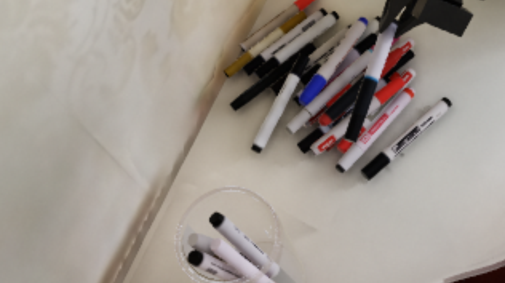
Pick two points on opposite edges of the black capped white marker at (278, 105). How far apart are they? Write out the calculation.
Physical size ≈ 11.0 cm
Opposite edges: (254, 151), (295, 75)
Apparent size = √((295 − 254)² + (151 − 75)²) = 86 px
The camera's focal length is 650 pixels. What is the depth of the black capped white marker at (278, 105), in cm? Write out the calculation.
Depth = focal length × physical size ÷ apparent size = 650 × 11.0 ÷ 86 = 83.1 cm
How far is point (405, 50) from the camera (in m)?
0.814
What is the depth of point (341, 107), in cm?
77.7
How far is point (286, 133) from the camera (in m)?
0.812
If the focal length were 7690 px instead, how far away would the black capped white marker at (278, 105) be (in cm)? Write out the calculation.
Depth = focal length × physical size ÷ apparent size = 7690 × 11.0 ÷ 86 = 983.6 cm
